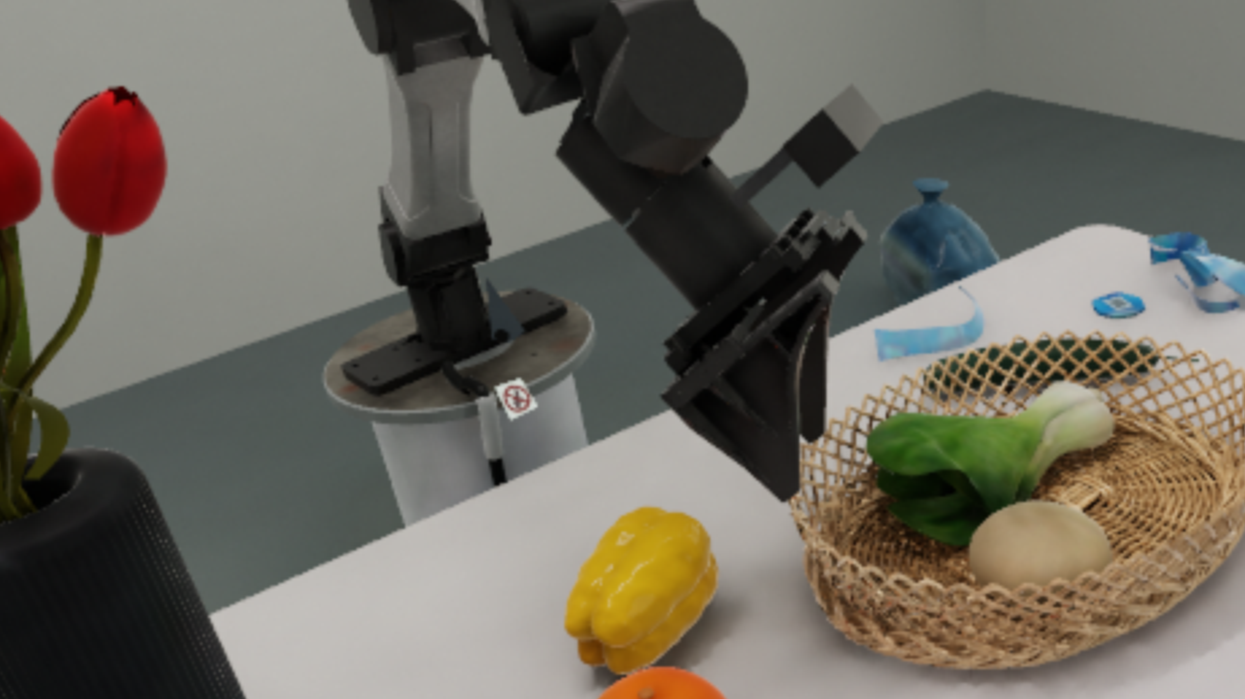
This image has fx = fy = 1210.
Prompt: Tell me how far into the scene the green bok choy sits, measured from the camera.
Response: 28.1 inches.

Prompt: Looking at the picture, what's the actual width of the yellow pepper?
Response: 2.6 inches.

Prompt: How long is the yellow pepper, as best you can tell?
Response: 3.8 inches.

